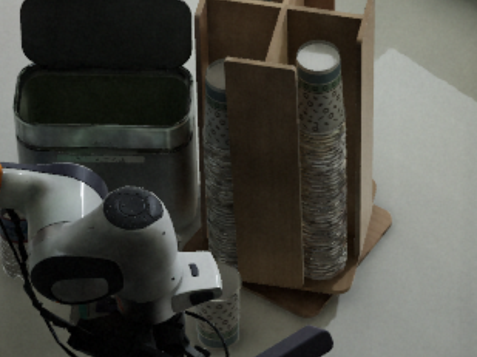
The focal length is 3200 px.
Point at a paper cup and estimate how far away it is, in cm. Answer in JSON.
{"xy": [320, 82], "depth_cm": 418.3}
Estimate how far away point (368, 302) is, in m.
4.47
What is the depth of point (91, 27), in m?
4.43
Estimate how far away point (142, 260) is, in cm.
384.9
